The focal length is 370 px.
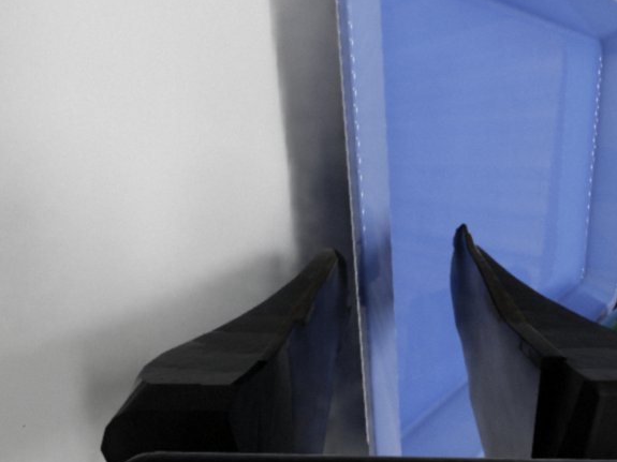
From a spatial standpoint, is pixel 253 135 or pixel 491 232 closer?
pixel 253 135

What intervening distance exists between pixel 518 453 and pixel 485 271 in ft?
0.107

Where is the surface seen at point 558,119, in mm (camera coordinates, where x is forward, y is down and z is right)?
(234, -80, 179)

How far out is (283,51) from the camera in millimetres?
120

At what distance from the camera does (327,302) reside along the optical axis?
88mm

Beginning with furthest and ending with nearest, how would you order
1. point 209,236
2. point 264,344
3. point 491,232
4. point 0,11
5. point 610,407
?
point 491,232, point 209,236, point 0,11, point 264,344, point 610,407

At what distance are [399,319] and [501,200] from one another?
0.101m

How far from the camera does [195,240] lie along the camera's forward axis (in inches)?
4.54

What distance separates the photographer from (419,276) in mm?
170

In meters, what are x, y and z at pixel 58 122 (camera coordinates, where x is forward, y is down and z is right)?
(0.095, -0.024, -0.054)

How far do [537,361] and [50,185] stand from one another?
0.104 m

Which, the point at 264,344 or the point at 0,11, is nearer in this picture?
the point at 264,344

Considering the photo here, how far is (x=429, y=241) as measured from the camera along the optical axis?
0.171m

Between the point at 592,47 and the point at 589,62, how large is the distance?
0.041ft

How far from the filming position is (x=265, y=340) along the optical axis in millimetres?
62

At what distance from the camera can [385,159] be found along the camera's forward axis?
0.106 metres

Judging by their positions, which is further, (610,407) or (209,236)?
(209,236)

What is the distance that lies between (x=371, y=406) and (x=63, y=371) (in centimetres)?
8.4

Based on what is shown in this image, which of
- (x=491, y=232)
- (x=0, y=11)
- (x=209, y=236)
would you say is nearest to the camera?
(x=0, y=11)

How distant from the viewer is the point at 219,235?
11.9cm

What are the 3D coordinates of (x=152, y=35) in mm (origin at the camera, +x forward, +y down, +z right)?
(101, -49, -37)

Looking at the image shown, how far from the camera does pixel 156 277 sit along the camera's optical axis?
0.365 feet

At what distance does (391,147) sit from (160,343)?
0.342 ft
